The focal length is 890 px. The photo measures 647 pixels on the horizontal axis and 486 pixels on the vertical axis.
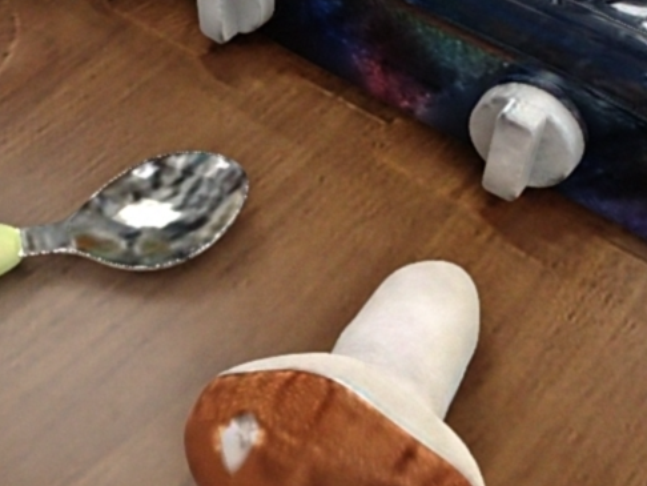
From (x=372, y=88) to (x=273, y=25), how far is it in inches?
1.37

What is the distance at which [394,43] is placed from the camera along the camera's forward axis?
22.4 centimetres

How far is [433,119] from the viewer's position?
23.5cm

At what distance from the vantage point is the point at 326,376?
151 millimetres

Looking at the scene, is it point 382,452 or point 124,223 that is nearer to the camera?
point 382,452

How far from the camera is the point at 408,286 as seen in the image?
0.185 m

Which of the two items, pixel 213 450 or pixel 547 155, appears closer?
pixel 213 450

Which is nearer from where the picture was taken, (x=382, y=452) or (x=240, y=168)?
(x=382, y=452)

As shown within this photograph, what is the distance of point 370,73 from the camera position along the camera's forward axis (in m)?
0.238

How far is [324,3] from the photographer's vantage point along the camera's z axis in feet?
0.754

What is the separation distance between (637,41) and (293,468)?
121 millimetres

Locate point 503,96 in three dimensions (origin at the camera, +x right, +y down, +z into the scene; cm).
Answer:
(4.1, -3.3, 20.3)

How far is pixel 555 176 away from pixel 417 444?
88 millimetres

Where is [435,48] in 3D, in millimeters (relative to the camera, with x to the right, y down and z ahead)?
(27, -47, 216)

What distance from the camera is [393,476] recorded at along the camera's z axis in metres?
0.143

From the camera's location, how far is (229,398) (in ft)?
0.498
